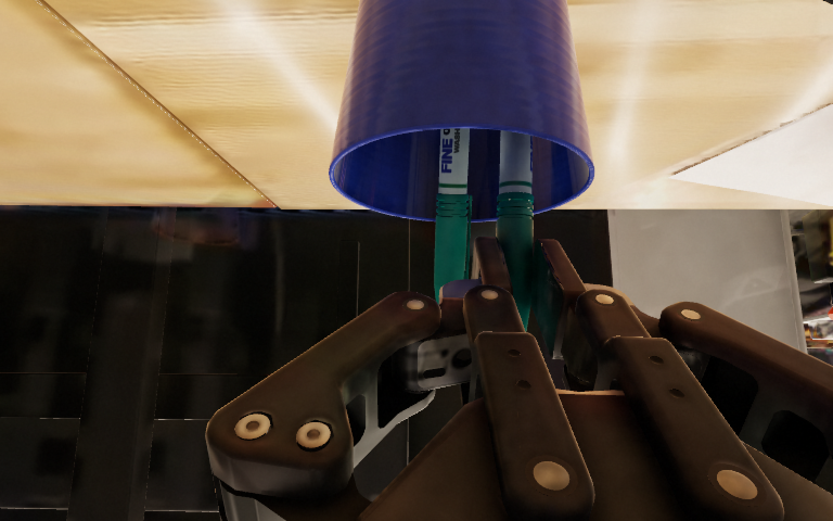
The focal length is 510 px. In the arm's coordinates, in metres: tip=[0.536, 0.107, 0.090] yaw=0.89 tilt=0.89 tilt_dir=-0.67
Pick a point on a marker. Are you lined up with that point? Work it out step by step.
Marker: at (459, 137)
Where the gripper would land if lowered straight down: (513, 225)
Gap right in the image ≈ -0.018 m
Gap up in the image ≈ -0.005 m (measured parallel to the ground, though from here the point appears above the landing spot)
Image right, in the arm's axes = (cos(yaw), sin(yaw)) = (cos(0.89), sin(0.89)) = (0.629, 0.777)
Image up, in the arm's axes = (-sin(yaw), cos(yaw)) = (-0.777, 0.629)
Move = gap right × image right + gap up × image up = -0.018 × (0.629, 0.777) + (-0.005) × (-0.777, 0.629) = (-0.007, -0.017) m
Goal = tip + move = (0.536, 0.107) + (-0.007, -0.017) = (0.529, 0.090) m
Distance to move = √((-0.007)² + (-0.017)²) = 0.018 m
Lined up (within 0.02 m)? 0.018 < 0.02, so yes
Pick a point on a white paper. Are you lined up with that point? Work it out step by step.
White paper: at (796, 163)
Where the gripper would land if lowered straight down: (513, 225)
Gap right in the image ≈ 0.239 m
Gap up in the image ≈ -0.172 m (measured parallel to the ground, though from here the point appears above the landing spot)
Image right, in the arm's axes = (cos(yaw), sin(yaw)) = (cos(0.89), sin(0.89)) = (0.629, 0.777)
Image up, in the arm's axes = (-sin(yaw), cos(yaw)) = (-0.777, 0.629)
Move = gap right × image right + gap up × image up = 0.239 × (0.629, 0.777) + (-0.172) × (-0.777, 0.629) = (0.284, 0.078) m
Goal = tip + move = (0.536, 0.107) + (0.284, 0.078) = (0.820, 0.185) m
Distance to move = √(0.284² + 0.078²) = 0.295 m
Lined up (within 0.02 m)? 0.295 ≥ 0.02, so no
